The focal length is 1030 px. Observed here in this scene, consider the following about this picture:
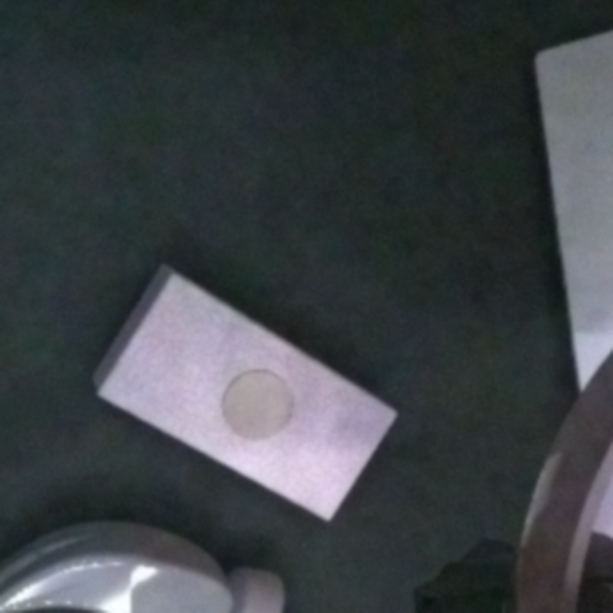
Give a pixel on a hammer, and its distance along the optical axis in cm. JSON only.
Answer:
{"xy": [154, 595], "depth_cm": 26.6}

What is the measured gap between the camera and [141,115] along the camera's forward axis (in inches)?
10.92

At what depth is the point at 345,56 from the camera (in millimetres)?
288

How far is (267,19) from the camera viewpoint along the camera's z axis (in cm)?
28.2

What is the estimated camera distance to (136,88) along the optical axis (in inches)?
10.87

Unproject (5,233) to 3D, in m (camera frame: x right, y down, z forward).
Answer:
(-0.074, -0.017, 0.273)

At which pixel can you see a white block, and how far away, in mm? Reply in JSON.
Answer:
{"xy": [175, 354], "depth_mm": 265}

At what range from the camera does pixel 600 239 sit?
30.7cm

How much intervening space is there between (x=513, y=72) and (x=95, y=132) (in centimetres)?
11.6

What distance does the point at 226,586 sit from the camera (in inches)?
10.85

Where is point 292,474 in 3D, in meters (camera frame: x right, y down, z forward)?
(-0.004, 0.045, 0.277)

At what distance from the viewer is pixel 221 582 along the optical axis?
275mm

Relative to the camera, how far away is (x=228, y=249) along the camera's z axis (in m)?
0.29
